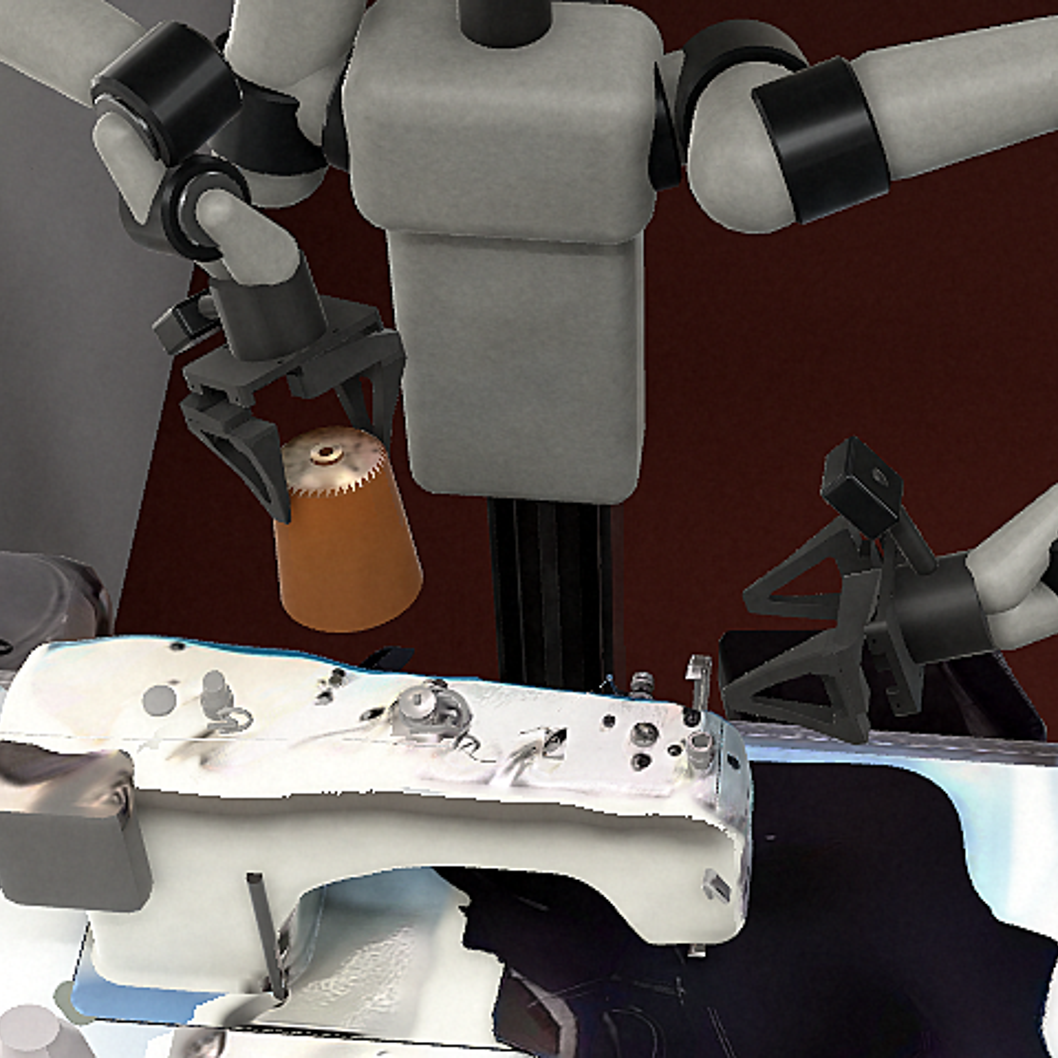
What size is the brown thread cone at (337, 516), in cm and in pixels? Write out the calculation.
Physical span ≈ 12.2 cm
Opposite edges: (320, 427), (360, 629)
Span in the image = √((360 - 320)² + (629 - 427)²) = 206 px
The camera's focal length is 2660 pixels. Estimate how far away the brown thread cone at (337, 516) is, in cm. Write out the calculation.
Distance = focal length × physical span / span in the image = 2660 × 12.2 / 206 = 157.5 cm
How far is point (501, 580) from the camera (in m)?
2.210
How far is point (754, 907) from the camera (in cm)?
180.8
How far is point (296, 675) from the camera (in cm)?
166.5
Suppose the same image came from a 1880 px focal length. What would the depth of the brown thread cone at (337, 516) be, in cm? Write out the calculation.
Distance = focal length × physical span / span in the image = 1880 × 12.2 / 206 = 111.3 cm
